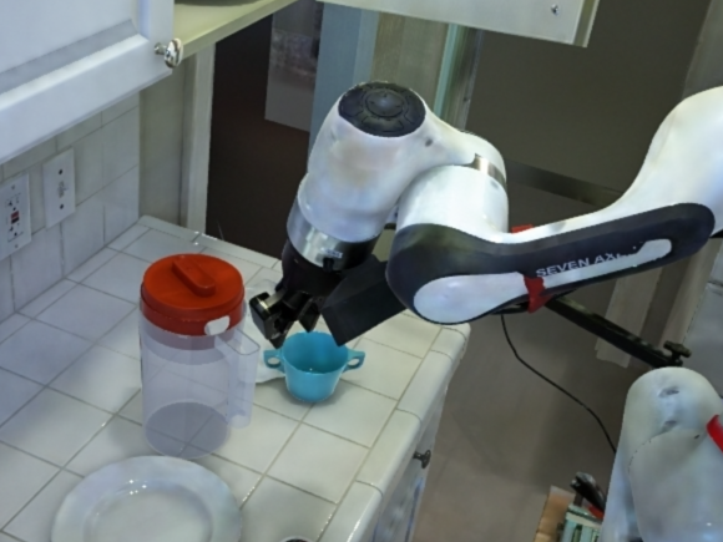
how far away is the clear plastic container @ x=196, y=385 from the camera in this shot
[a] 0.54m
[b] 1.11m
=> b
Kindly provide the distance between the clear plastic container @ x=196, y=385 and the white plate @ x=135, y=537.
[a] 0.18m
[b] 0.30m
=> a
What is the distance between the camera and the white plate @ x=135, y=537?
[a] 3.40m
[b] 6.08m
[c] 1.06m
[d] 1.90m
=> c
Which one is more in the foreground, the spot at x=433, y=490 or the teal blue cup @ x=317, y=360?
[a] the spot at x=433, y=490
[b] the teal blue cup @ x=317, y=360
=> b
